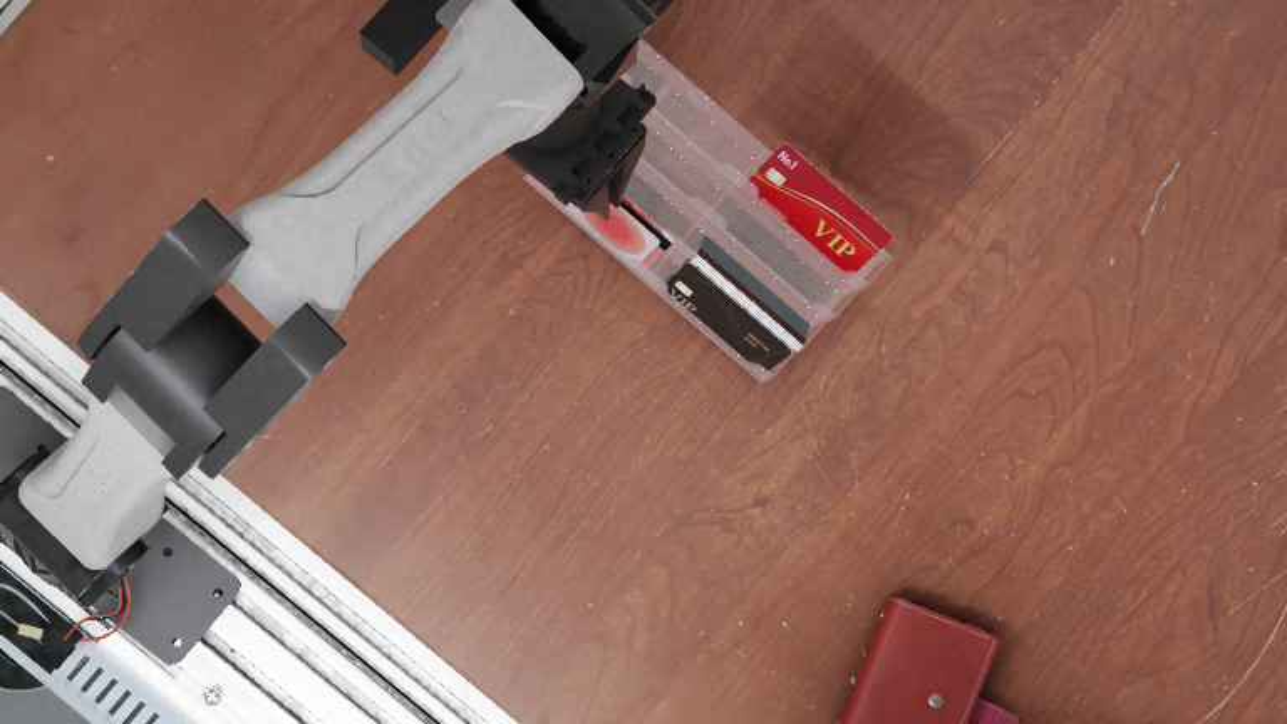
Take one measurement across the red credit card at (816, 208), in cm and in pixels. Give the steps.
True size ≈ 8.5 cm
Opposite edges: (764, 163), (873, 257)
Apparent size = sqrt((873 - 764)^2 + (257 - 163)^2) = 144 px
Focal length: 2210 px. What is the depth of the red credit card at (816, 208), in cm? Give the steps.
Distance from the camera = focal length * true size / apparent size = 2210 * 8.5 / 144 = 130.5 cm
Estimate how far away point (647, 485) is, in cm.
139.5
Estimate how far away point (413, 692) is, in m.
1.406
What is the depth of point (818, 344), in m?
1.400
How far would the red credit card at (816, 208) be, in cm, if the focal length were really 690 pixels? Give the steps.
Distance from the camera = focal length * true size / apparent size = 690 * 8.5 / 144 = 40.7 cm
